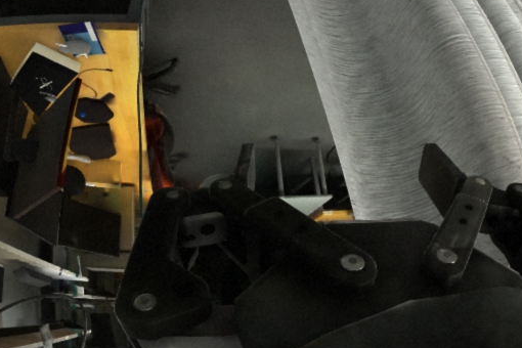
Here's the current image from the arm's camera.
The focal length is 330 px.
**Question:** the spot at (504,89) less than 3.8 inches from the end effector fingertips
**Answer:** nope

